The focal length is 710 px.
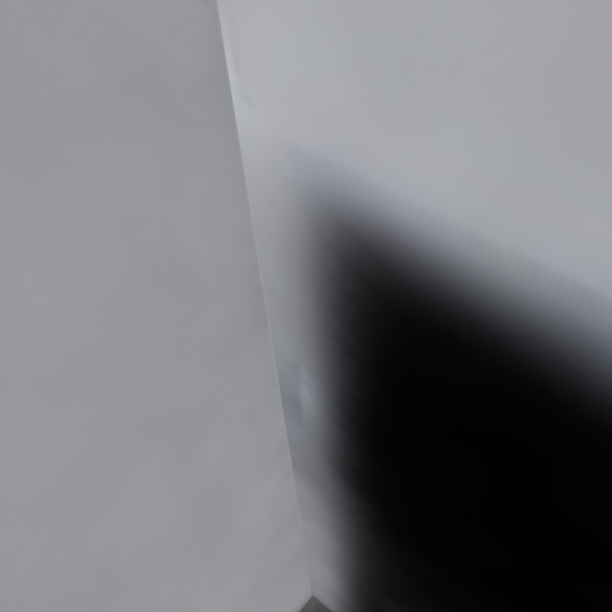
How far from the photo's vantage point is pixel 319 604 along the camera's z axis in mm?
1689

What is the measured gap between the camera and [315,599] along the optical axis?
1698 millimetres

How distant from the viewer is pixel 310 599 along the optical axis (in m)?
1.698

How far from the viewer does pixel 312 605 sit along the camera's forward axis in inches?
66.50

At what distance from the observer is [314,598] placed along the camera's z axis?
5.572ft

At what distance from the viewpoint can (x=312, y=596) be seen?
1.701 meters

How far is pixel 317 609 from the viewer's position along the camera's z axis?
168.2 centimetres
